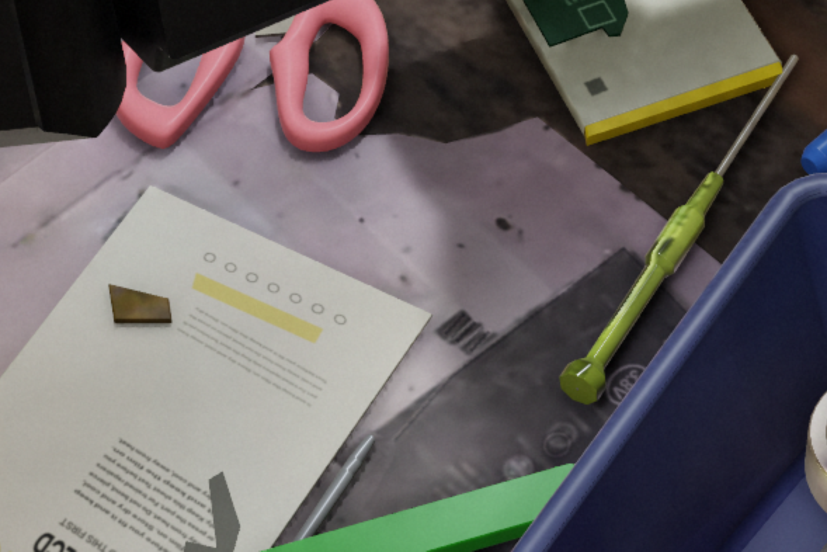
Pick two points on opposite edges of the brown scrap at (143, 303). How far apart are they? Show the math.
Real size ≈ 1.8 cm
Endpoints: (111, 303), (169, 303)
Size in pixels = 169 - 111 = 58 px
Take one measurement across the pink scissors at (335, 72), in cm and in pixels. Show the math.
Real size ≈ 4.1 cm
Endpoints: (276, 97), (388, 51)
Size in pixels = √((388 - 276)² + (97 - 51)²) = 121 px
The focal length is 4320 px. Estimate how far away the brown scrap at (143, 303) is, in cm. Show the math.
Distance = focal length × real size / size in pixels = 4320 × 1.8 / 58 = 134.1 cm
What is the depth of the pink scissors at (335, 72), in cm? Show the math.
Distance = focal length × real size / size in pixels = 4320 × 4.1 / 121 = 146.4 cm
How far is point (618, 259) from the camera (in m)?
1.378
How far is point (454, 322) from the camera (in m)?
1.362
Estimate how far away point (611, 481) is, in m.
1.249
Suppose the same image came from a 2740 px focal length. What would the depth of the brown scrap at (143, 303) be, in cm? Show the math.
Distance = focal length × real size / size in pixels = 2740 × 1.8 / 58 = 85.0 cm
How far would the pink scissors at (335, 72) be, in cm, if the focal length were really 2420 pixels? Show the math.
Distance = focal length × real size / size in pixels = 2420 × 4.1 / 121 = 82.0 cm
